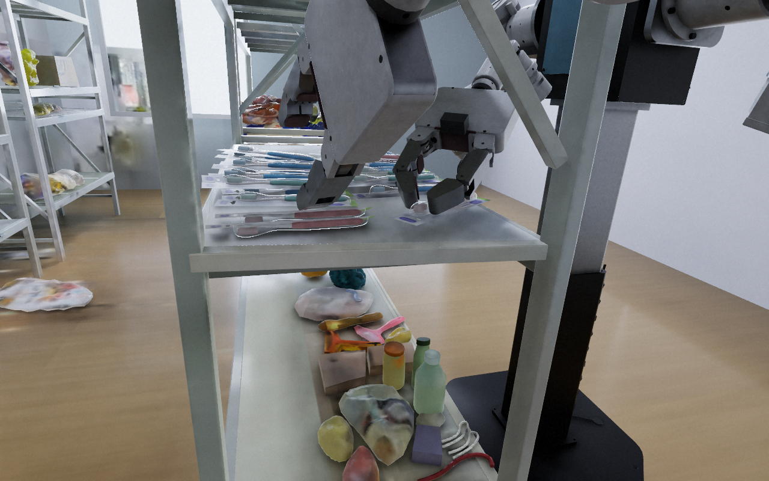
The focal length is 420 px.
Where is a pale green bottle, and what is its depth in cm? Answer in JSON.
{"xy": [425, 394], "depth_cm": 89.3}
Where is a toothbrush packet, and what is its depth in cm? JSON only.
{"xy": [389, 192], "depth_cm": 85.0}
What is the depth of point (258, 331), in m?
1.225
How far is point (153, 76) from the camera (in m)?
0.387
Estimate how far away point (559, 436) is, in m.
1.189
